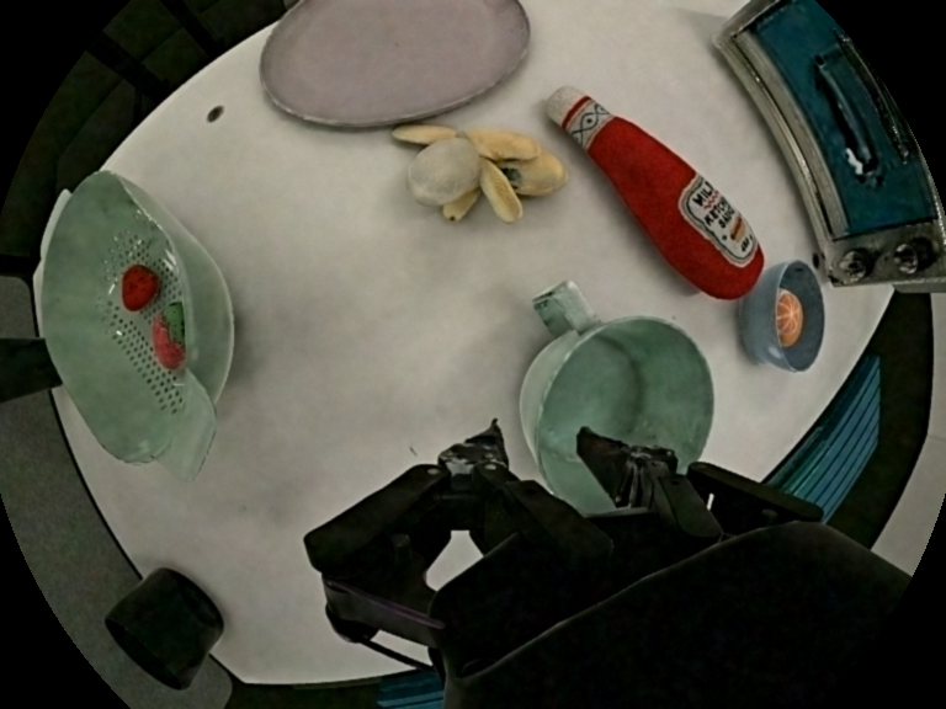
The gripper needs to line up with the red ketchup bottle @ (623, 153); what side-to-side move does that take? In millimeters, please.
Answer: 74 mm to the right
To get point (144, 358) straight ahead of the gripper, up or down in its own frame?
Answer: up
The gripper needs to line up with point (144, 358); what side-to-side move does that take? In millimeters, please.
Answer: 360 mm to the left
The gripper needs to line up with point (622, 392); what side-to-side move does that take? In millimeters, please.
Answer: 85 mm to the right
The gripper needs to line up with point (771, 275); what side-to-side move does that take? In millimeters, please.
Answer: 242 mm to the right
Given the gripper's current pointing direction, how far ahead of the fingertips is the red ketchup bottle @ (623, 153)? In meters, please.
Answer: 0.025 m
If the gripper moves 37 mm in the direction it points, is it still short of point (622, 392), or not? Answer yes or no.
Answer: yes
